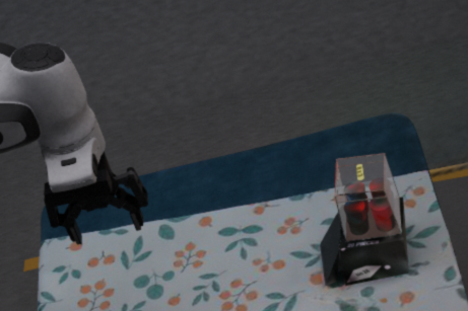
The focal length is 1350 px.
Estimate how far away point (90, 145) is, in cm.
185.8
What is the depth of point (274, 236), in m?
2.369
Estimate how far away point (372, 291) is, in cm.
222.0
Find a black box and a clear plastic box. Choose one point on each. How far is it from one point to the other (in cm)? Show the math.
Black box: at (357, 268), depth ≈ 222.2 cm
Clear plastic box: at (370, 224), depth ≈ 217.8 cm
Offset in the image plane ≈ 7.7 cm
Depth offset = 222.2 − 217.8 = 4.4 cm
Total distance = √(offset in the image plane² + depth offset²) = √(7.7² + 4.4²) = 8.9 cm
